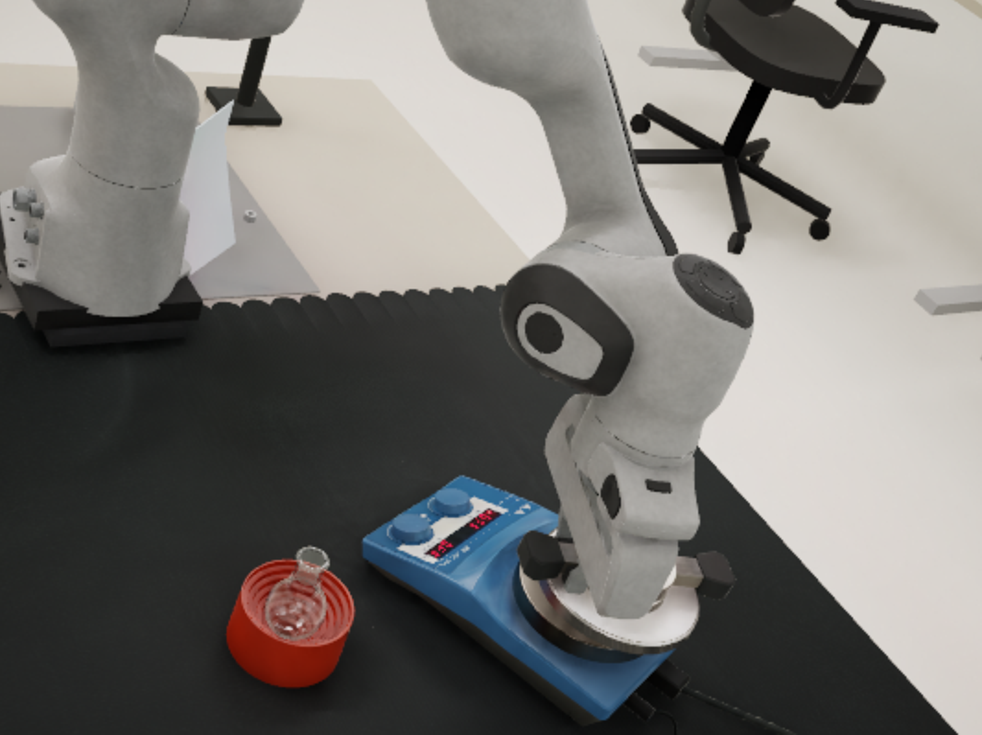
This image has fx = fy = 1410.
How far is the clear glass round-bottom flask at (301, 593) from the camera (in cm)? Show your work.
Physical size ≈ 4.4 cm
Edge pixels: (269, 592), (324, 594)
Size in pixels = sqrt((324 - 269)^2 + (594 - 592)^2) = 55 px
Distance = focal length * physical size / size in pixels = 1410 * 4.4 / 55 = 112.8 cm
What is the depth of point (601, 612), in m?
1.056
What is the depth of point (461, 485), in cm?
135.8
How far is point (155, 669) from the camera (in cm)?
110.5
